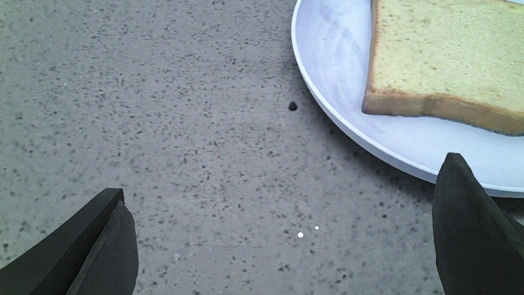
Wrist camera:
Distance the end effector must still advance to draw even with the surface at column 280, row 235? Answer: About 4.7 in.
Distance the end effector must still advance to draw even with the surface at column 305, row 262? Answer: About 4.2 in.
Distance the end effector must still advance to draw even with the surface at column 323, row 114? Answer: About 7.7 in.
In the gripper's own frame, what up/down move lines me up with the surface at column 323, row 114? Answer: 2.0 in down.
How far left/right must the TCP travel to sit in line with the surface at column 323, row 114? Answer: 1.2 in right.
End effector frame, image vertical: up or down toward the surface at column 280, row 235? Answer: Down.
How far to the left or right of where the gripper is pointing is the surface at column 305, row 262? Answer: 0.6 in right.
